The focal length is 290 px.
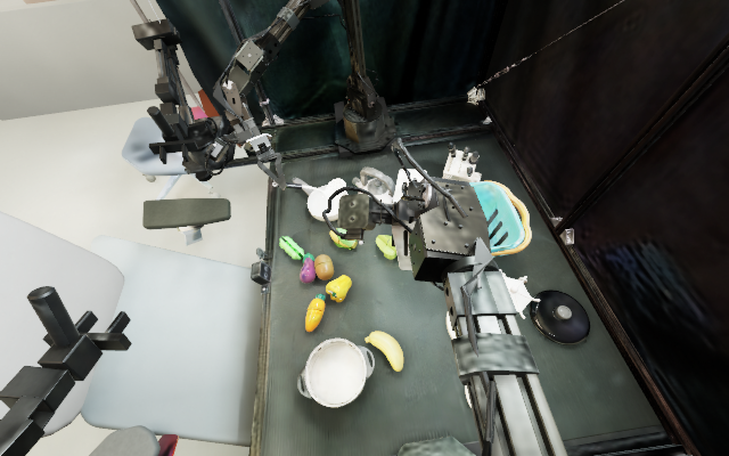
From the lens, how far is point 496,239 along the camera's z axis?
0.697m

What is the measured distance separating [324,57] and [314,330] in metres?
0.808

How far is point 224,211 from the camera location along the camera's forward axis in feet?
2.987

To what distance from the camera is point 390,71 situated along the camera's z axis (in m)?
0.965

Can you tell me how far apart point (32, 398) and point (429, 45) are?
1.108 metres

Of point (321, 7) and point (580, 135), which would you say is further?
point (321, 7)

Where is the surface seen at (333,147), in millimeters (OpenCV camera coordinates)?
(-103, -263, 945)

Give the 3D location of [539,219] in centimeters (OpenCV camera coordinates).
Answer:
(46.3, -2.3, 76.4)

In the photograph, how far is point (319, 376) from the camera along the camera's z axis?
1.939 feet

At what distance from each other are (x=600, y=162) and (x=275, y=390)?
810 mm

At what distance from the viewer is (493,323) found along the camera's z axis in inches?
7.96

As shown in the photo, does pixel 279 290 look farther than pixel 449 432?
Yes

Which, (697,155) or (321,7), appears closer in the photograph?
(697,155)

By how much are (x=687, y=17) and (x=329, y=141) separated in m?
0.820

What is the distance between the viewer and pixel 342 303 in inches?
26.57

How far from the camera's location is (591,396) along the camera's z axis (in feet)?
1.785

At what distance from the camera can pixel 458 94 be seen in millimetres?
1053
